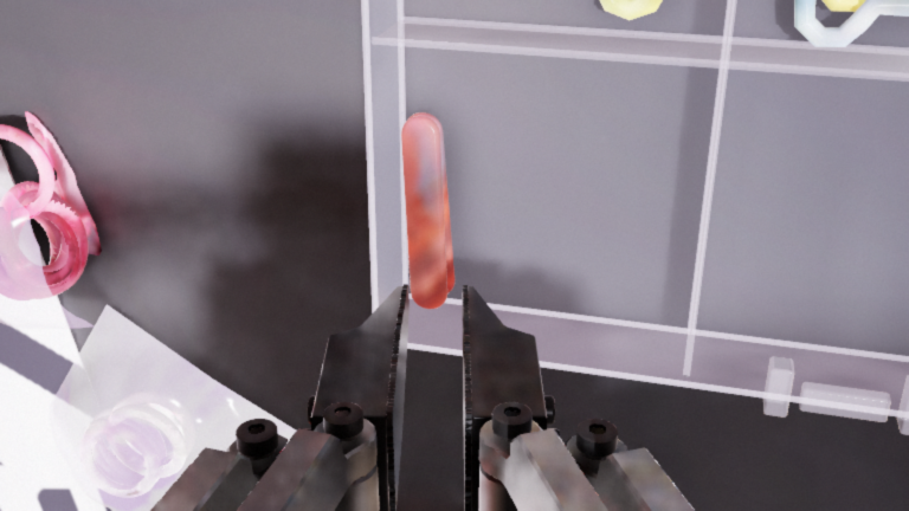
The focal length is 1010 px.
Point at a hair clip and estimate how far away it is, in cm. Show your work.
Location: (424, 205)
Opposite edges: (422, 112), (433, 308)
Apparent span = √((433 − 422)² + (308 − 112)²) = 196 px
Actual span ≈ 4.5 cm
Distance = focal length × actual span ÷ apparent span = 1010 × 4.5 ÷ 196 = 23.2 cm
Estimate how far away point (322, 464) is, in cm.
14.1
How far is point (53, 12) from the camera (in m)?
0.24
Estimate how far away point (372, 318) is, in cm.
19.5
